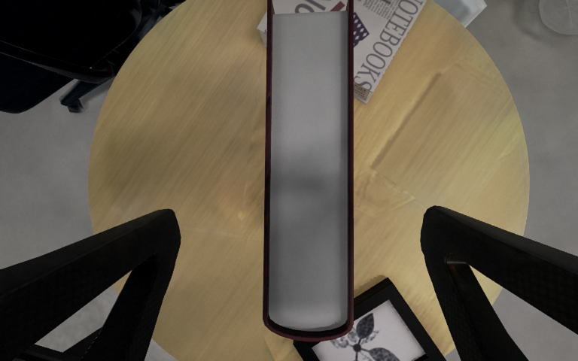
Depth-wise, of the spot at (91, 83) and the dark red hardcover book at (291, 280), the nearer is the dark red hardcover book at (291, 280).
The distance from the camera to the spot at (304, 260) comes out to 12 cm.
The spot at (298, 283) lies at roughly 12 cm from the camera.
Measured in 3D, the distance from the spot at (339, 207) to the dark red hardcover book at (291, 280) is 4 cm.
